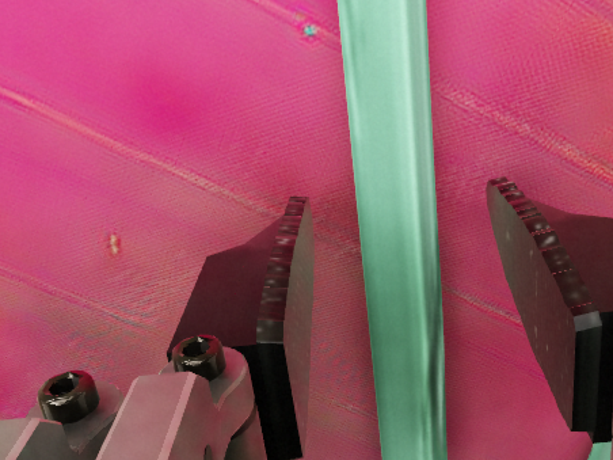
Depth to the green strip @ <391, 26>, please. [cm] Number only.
12.6
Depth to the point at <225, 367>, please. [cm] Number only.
7.4
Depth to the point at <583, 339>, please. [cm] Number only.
7.7
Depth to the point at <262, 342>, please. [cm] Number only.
7.9
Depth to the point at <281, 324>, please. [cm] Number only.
8.0
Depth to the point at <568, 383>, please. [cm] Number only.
8.1
